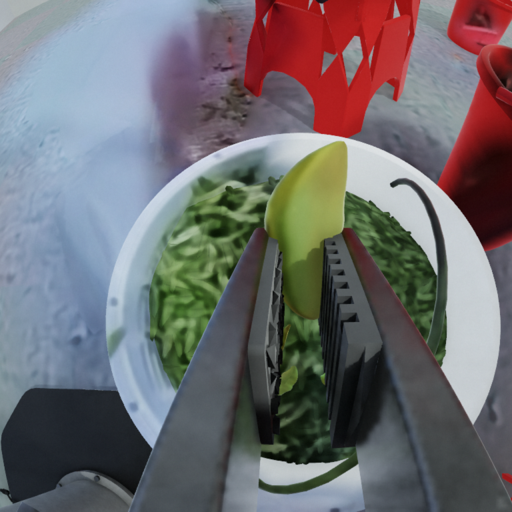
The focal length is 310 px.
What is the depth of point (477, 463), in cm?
1.8
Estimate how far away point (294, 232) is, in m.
0.06
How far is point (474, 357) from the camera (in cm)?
26.6
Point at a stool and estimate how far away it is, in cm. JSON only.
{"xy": [293, 41], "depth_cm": 52.6}
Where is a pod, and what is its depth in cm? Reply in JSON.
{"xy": [298, 197], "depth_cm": 5.8}
